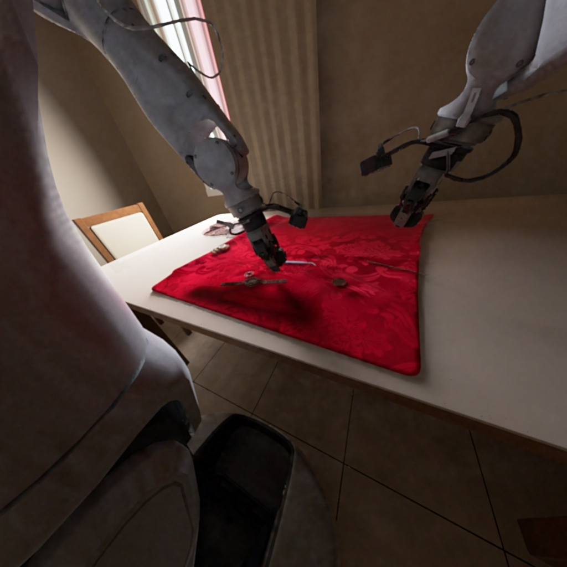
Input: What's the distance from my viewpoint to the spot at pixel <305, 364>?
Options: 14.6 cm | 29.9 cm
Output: 29.9 cm
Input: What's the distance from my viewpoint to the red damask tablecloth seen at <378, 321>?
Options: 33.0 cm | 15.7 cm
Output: 33.0 cm
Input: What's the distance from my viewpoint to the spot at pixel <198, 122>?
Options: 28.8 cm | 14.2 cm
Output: 28.8 cm
